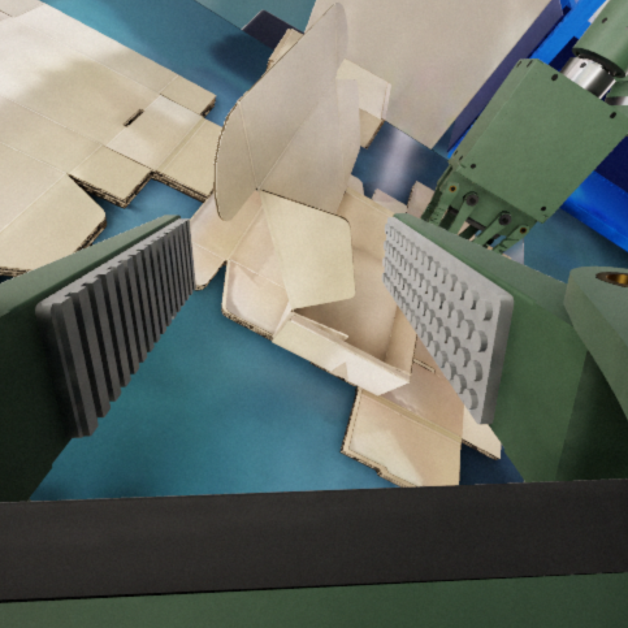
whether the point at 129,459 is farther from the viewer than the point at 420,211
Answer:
No
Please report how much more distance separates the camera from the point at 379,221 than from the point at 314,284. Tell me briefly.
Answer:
Depth-wise, the point at 379,221 exceeds the point at 314,284 by 13.8 cm.
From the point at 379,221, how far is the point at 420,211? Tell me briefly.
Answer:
Going straight from the point at 379,221 to the point at 420,211 covers 14.0 cm.
